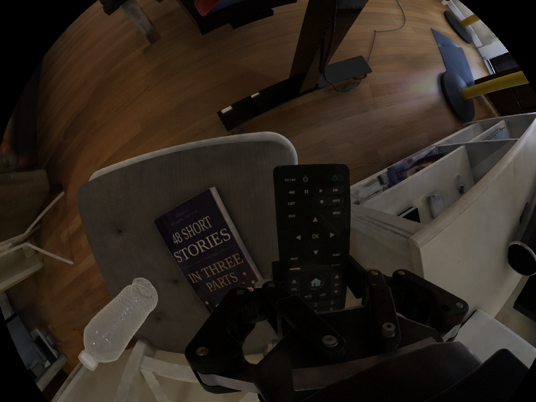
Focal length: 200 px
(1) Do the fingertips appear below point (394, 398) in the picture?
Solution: No.
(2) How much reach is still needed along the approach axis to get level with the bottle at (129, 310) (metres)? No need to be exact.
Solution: About 0.04 metres.
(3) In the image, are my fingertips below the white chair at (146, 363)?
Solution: No.
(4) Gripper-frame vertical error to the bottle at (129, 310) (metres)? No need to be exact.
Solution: 0.10 metres down.
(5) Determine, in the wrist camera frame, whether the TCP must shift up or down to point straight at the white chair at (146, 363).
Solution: Down.
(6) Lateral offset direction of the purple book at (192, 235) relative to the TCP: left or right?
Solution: Left.
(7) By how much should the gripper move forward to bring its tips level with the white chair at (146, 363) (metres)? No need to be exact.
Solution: About 0.08 metres.
